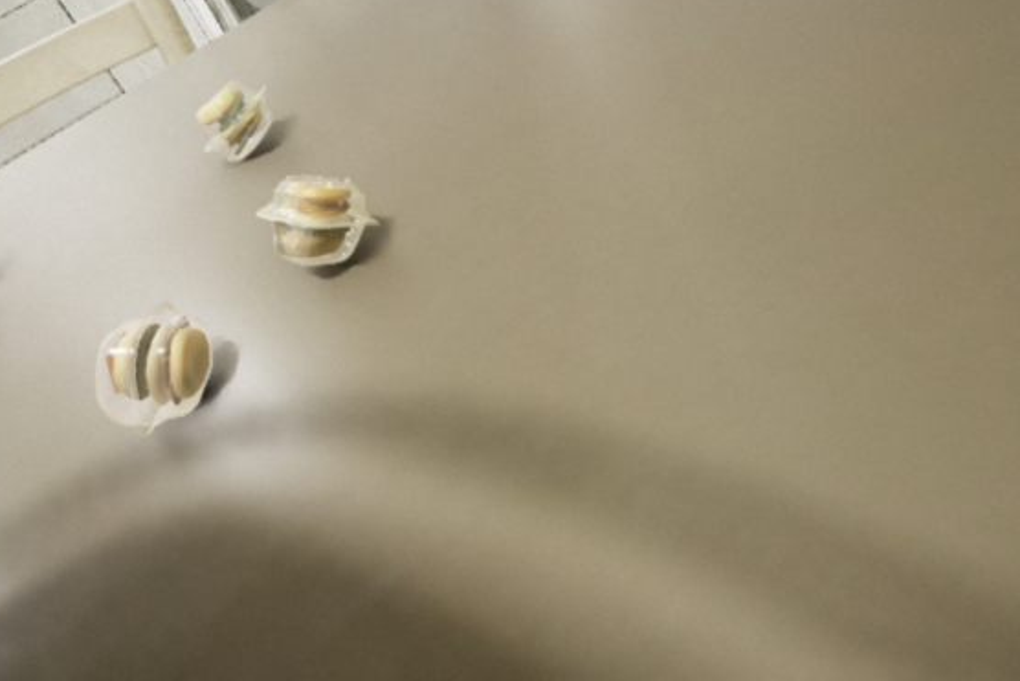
Can you estimate how wide the wrapped sweet at (232, 127) actually is?
A) 1.9 cm
B) 3.6 cm
B
closer to camera: the wrapped sweet at (232, 127) or the wooden chair?
A) the wrapped sweet
B) the wooden chair
A
